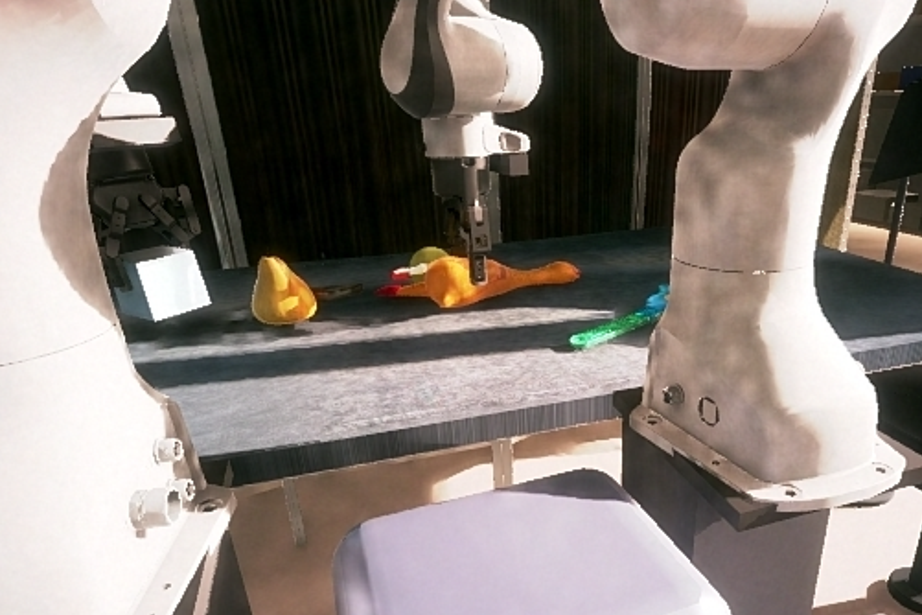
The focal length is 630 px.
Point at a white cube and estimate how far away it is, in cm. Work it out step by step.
Location: (162, 266)
Endpoints: (116, 294), (198, 269)
Span in pixels = sqrt((198 - 116)**2 + (294 - 269)**2) = 86 px
Actual span ~ 9.5 cm
Depth = focal length * actual span / span in pixels = 630 * 9.5 / 86 = 69.6 cm
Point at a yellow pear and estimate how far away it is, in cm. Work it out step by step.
Location: (276, 301)
Endpoints: (255, 314), (296, 274)
Span in pixels = sqrt((296 - 255)**2 + (314 - 274)**2) = 57 px
Actual span ~ 7.2 cm
Depth = focal length * actual span / span in pixels = 630 * 7.2 / 57 = 79.6 cm
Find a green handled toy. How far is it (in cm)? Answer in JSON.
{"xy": [652, 302], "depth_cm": 82.6}
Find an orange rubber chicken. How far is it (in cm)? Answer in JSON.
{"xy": [451, 286], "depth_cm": 84.2}
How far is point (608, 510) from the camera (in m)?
0.413
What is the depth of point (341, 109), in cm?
118.2
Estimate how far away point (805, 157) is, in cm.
43.8
